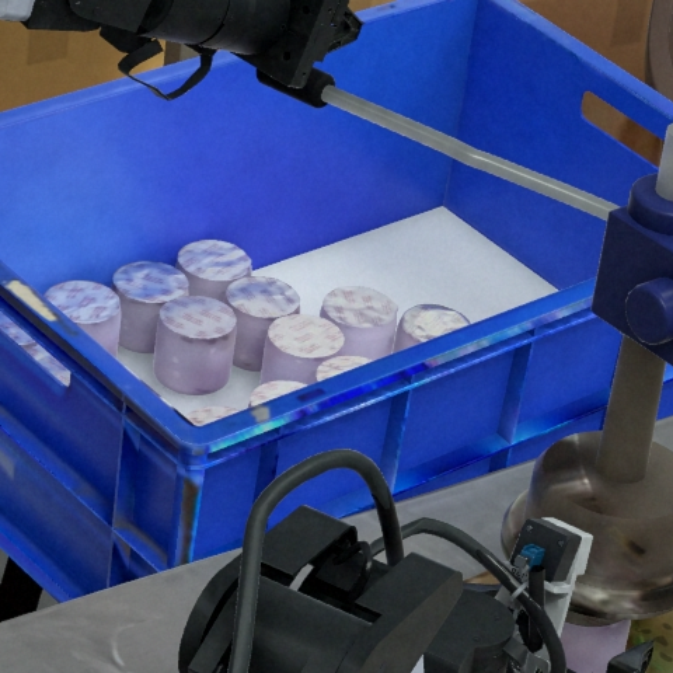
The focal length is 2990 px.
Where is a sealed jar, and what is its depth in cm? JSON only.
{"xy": [181, 325], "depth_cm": 238.0}
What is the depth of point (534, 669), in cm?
170.0
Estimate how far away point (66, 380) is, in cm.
229.7
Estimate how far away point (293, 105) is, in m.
2.50
